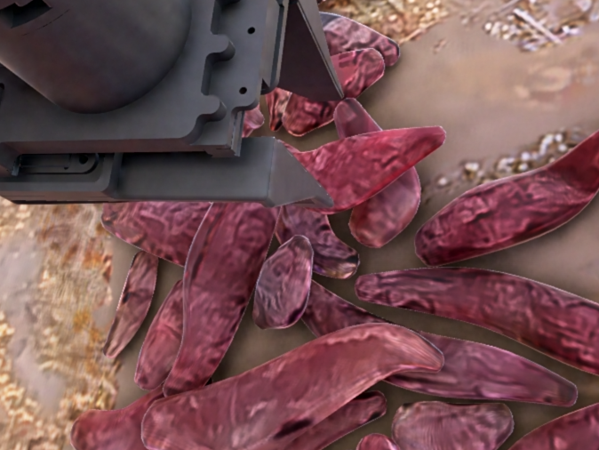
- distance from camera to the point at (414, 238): 341 millimetres
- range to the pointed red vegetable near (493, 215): 309 millimetres
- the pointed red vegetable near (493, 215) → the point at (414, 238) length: 42 millimetres
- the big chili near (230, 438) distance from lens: 334 millimetres
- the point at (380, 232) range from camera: 343 millimetres
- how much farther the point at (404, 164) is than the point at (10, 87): 85 millimetres
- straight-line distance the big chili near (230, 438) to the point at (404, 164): 138 millimetres
